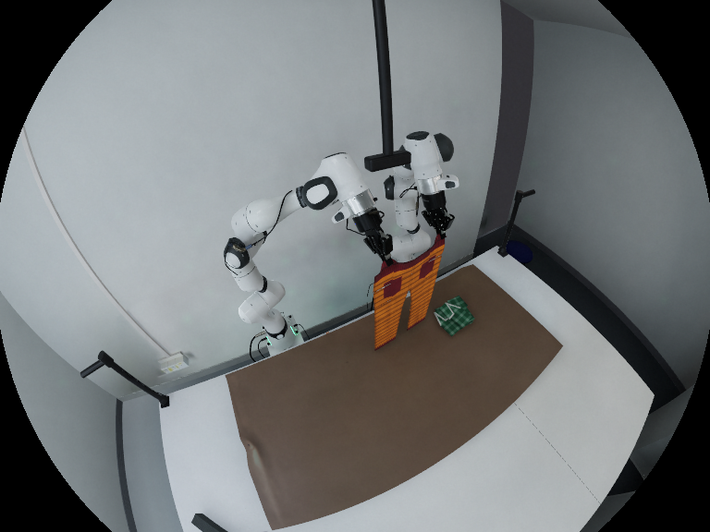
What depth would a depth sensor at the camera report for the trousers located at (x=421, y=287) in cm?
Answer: 93.5 centimetres
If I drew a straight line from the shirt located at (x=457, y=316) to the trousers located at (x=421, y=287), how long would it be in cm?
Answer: 38.8 centimetres
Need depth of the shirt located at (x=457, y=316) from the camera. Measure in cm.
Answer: 116.6 centimetres
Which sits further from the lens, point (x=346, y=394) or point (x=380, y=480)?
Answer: point (x=346, y=394)
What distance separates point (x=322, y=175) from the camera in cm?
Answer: 63.5 centimetres
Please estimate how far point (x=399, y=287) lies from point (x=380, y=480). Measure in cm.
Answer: 74.6 centimetres
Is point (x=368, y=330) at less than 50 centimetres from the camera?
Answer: no
